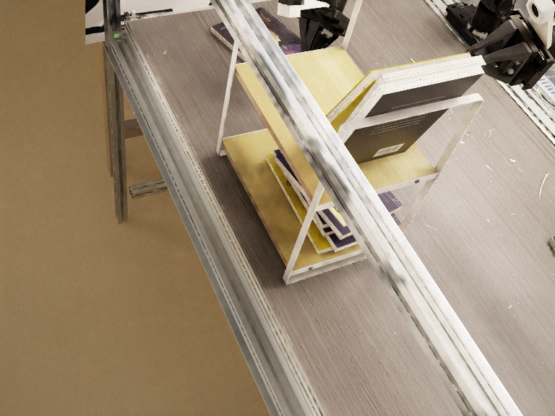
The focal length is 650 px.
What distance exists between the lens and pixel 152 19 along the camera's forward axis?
4.511 feet

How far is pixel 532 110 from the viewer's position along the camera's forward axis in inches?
54.55

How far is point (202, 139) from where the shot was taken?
1.188 metres

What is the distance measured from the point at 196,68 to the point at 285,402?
683 millimetres

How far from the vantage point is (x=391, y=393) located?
0.935m

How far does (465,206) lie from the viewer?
1.185 metres

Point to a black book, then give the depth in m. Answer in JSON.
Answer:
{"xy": [420, 91], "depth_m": 0.740}

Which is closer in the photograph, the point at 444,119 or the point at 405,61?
the point at 444,119

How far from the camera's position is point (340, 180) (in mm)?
619

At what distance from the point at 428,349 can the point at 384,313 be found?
1.552ft

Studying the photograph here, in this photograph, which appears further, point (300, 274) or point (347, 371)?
point (300, 274)

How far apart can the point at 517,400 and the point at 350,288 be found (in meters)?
0.298

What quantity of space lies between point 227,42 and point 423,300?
0.933 metres

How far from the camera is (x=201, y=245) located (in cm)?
115.9

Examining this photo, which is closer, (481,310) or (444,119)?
(481,310)

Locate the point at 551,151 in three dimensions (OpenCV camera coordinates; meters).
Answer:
(0.560, -0.116, 1.318)

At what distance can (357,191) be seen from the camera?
0.626m

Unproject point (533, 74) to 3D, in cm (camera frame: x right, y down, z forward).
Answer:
(36.1, -18.9, 91.1)
